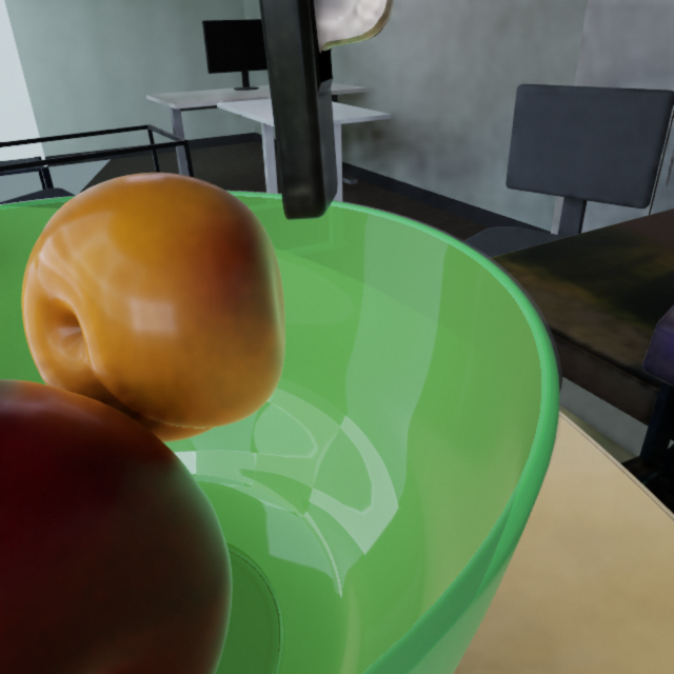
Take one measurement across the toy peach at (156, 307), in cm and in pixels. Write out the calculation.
Physical span ≈ 5.3 cm
Edge pixels: (22, 307), (284, 307)
Apparent span = 284 − 22 = 262 px
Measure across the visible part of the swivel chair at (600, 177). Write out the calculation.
Physical span ≈ 39.7 cm
Edge pixels: (508, 156), (652, 190)
Apparent span = √((652 − 508)² + (190 − 156)²) = 148 px
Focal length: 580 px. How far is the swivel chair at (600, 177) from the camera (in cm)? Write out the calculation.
Distance from the camera = focal length × physical span ÷ apparent span = 580 × 39.7 ÷ 148 = 155.6 cm
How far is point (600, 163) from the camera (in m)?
1.54
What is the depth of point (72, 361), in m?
0.12
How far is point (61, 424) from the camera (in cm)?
8.4
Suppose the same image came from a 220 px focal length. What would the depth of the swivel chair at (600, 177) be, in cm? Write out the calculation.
Distance from the camera = focal length × physical span ÷ apparent span = 220 × 39.7 ÷ 148 = 59.0 cm
